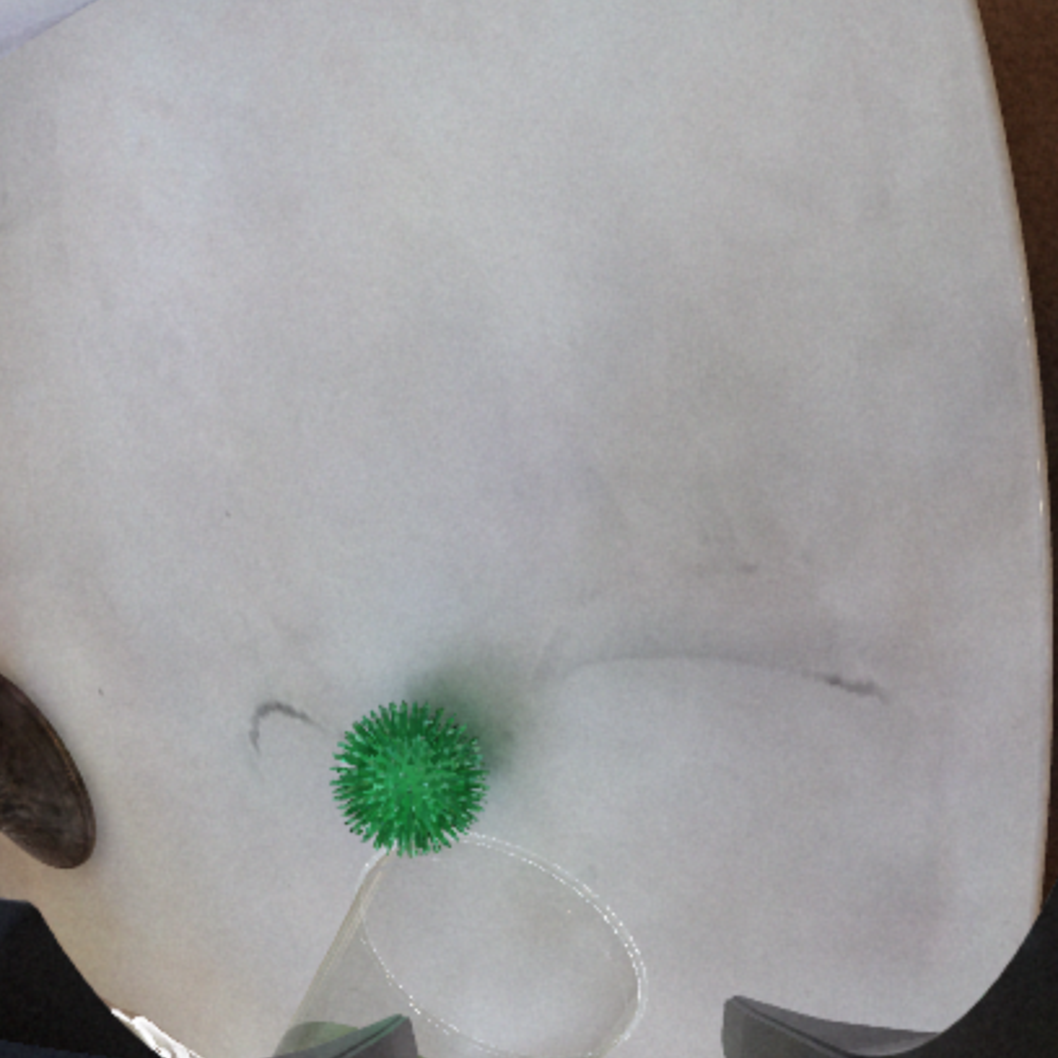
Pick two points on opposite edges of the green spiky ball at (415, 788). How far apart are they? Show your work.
Real size ≈ 3.8 cm
Edges: (372, 710), (448, 847)
Size in pixels = √((448 - 372)² + (847 - 710)²) = 157 px
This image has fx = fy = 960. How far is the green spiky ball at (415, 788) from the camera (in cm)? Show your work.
Depth = focal length × real size / size in pixels = 960 × 3.8 / 157 = 23.2 cm
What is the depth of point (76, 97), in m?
0.233
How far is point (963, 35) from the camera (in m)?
0.151
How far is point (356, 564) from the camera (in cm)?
23.7
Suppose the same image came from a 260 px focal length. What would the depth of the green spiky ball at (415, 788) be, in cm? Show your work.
Depth = focal length × real size / size in pixels = 260 × 3.8 / 157 = 6.3 cm
